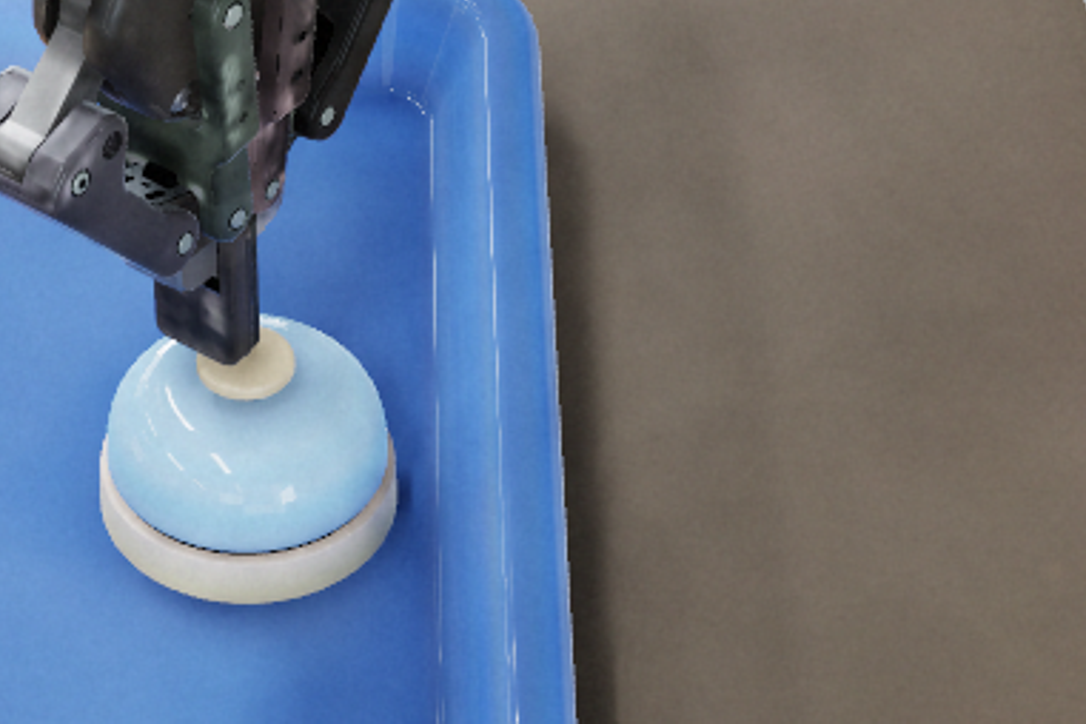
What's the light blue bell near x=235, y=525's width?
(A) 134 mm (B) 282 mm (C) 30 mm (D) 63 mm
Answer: (D) 63 mm
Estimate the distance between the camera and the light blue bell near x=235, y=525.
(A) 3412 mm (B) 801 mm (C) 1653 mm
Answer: (B) 801 mm
